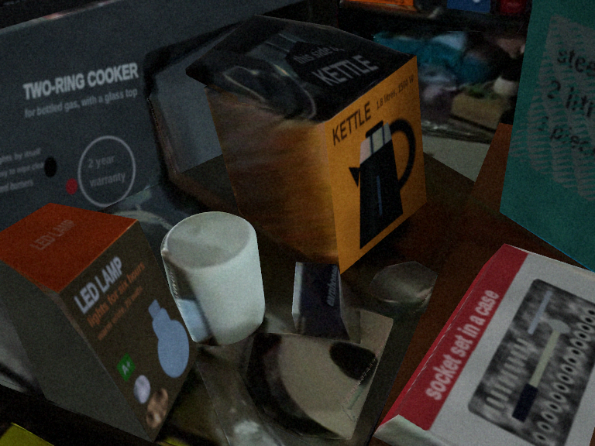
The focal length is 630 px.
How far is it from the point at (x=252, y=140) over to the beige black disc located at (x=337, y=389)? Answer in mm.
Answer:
277
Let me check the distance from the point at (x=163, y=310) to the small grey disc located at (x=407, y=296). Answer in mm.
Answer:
242
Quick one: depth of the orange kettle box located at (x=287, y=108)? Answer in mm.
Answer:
606
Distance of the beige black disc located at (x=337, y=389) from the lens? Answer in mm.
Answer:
554
